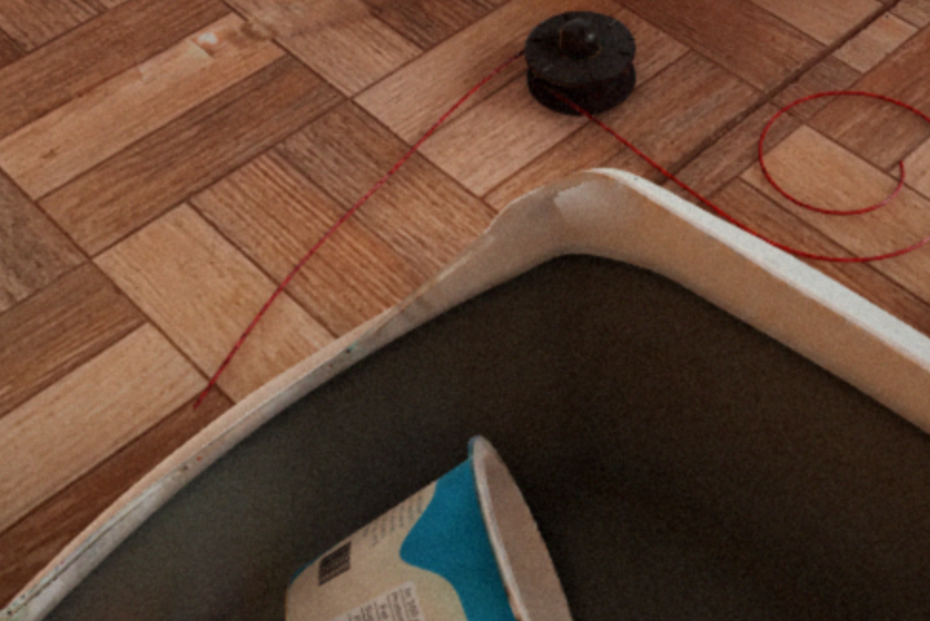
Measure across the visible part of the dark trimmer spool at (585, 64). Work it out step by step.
True size ≈ 5.3 cm
Opposite edges: (527, 64), (633, 64)
Size in the image = 633 - 527 = 106 px
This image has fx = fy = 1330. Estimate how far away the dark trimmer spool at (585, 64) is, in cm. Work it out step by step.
Depth = focal length · true size / size in the image = 1330 · 5.3 / 106 = 66.5 cm
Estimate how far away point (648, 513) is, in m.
0.508
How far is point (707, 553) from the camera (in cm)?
49.7
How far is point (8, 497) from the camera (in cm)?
53.1
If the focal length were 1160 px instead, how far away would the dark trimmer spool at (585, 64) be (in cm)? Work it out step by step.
Depth = focal length · true size / size in the image = 1160 · 5.3 / 106 = 58.0 cm
